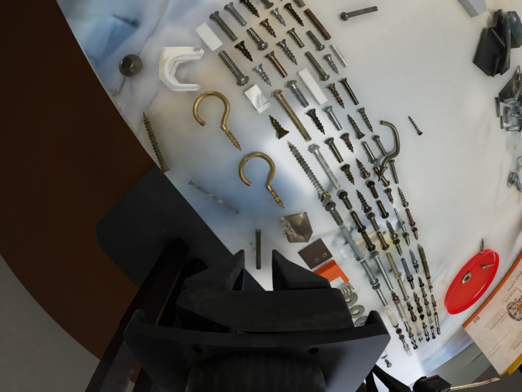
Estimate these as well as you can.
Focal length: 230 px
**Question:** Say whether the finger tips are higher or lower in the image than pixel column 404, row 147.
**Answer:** Lower

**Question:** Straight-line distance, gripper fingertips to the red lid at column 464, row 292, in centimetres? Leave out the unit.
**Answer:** 30.0

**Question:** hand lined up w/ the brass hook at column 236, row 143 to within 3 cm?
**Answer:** No

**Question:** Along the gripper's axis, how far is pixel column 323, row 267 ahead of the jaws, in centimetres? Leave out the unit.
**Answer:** 0.9

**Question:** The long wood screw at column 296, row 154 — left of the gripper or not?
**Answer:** No

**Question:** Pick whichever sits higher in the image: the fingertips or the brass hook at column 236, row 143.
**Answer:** The brass hook at column 236, row 143

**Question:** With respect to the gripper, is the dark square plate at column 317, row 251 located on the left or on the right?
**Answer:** right

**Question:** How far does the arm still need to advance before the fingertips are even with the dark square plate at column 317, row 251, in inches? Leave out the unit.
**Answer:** 0.4

